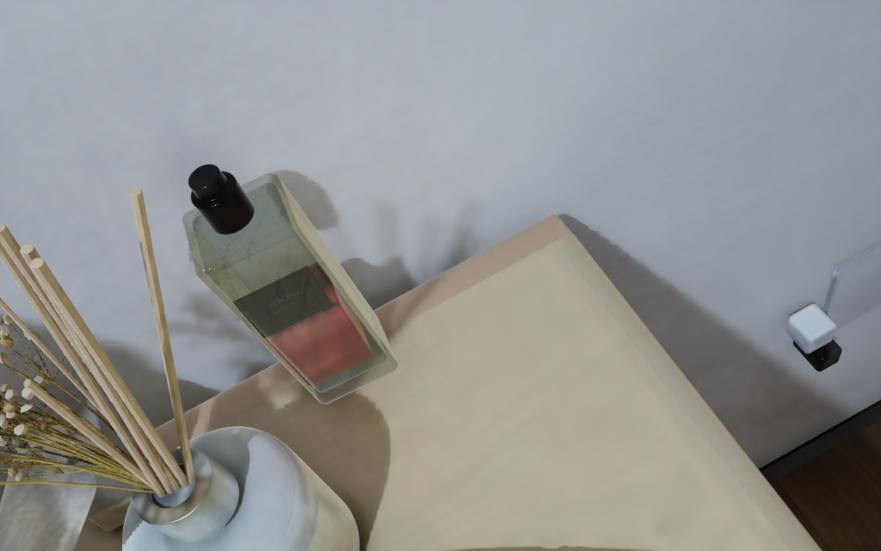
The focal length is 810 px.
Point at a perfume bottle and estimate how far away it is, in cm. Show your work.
Position in the image: (284, 301)
Opposite edges: (231, 315), (327, 247)
Apparent size = √((327 − 231)² + (315 − 247)²) = 118 px
Actual size ≈ 5.3 cm
Depth = focal length × actual size / apparent size = 810 × 5.3 / 118 = 36.4 cm
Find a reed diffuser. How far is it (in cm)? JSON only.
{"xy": [220, 482], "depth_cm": 29.3}
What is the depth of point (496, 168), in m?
0.432
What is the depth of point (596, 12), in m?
0.385
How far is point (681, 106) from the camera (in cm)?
46.0
